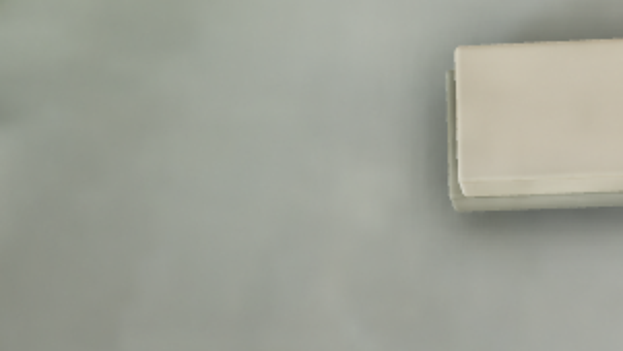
the camera and the surface at 27,98 more than 8 inches apart? (yes/no)
yes
The surface at 104,333 — depth (inches)? Say it as you would aloud.
twelve inches
How far apart, point to point, are the surface at 283,333 and the surface at 48,230 (inches)? Say it as you would aloud.
two inches
For this image, determine the depth of the surface at 281,316. I need it in inches. Say it as you would aloud.
twelve inches
The surface at 580,85 is it farther from camera than the surface at 31,110? (yes/no)
no
